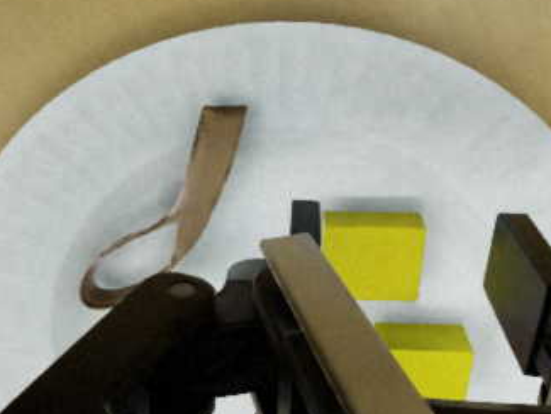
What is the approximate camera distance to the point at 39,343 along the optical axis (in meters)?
0.24

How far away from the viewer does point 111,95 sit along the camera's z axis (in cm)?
19.7

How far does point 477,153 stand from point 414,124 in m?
0.02

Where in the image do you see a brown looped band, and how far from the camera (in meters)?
(195, 209), 0.214 meters

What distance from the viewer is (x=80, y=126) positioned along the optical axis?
0.20 m

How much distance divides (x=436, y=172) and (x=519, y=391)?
9.1 cm

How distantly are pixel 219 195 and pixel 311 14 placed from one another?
0.06m

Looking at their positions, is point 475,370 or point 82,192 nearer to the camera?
point 82,192

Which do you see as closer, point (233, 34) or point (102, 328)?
point (102, 328)

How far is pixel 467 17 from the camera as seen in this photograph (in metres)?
0.20

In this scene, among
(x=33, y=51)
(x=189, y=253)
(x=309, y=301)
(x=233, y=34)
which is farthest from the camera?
(x=189, y=253)

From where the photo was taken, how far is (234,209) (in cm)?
22.8

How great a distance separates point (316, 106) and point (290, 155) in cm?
2.4

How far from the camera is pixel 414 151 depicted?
0.21 m

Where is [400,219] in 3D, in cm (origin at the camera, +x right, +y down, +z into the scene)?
(4.0, 0.4, 21.9)

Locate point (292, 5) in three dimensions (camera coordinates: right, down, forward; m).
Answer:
(0.005, -0.059, 0.204)

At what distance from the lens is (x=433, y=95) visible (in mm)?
194

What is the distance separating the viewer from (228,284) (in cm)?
13.2
